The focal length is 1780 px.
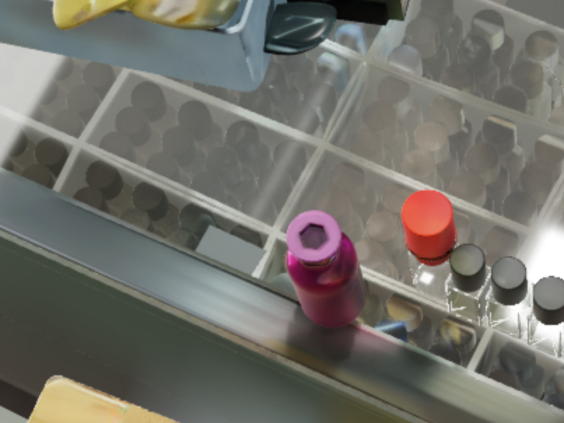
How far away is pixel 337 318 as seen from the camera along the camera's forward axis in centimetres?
121.6

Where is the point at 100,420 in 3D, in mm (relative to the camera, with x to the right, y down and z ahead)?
(-132, 152, 1292)

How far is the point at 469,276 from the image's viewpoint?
1.144 meters

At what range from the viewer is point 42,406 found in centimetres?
130.2

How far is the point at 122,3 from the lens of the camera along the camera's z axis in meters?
1.231

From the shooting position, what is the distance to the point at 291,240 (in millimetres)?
1137

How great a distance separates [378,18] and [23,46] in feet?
0.887

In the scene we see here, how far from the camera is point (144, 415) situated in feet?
4.228

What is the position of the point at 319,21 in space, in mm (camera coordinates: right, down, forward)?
(27, -136, 1288)

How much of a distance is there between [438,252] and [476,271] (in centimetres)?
2.7

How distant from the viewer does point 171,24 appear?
1.221 meters

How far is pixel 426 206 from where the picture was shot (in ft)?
3.700

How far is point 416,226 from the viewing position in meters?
1.124

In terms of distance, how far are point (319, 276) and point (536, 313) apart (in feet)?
0.459

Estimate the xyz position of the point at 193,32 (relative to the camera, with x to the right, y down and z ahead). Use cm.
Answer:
(-6.1, -12.3, 123.3)
